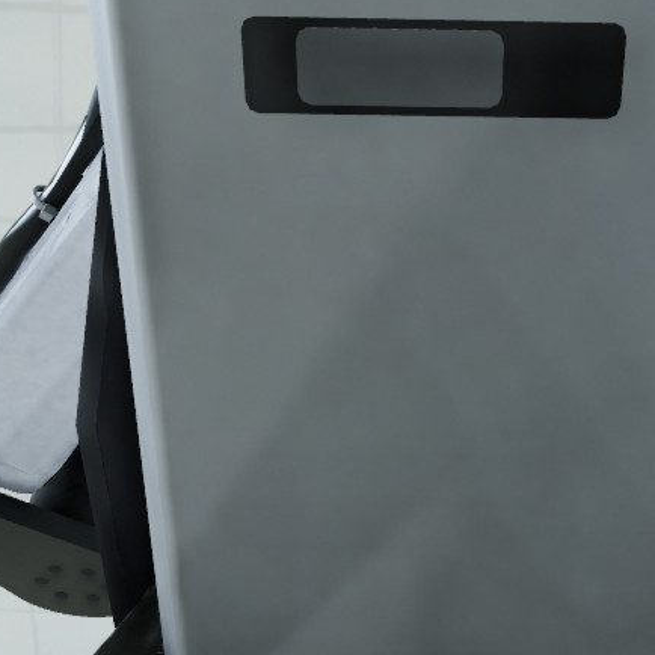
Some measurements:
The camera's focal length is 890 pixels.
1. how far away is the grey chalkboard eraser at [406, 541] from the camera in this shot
Approximately 7.6cm.
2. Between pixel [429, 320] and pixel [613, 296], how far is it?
Approximately 1.4cm.
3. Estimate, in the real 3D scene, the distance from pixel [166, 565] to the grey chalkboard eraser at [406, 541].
Approximately 2.1cm.
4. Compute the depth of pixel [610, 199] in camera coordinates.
Approximately 6.3cm.
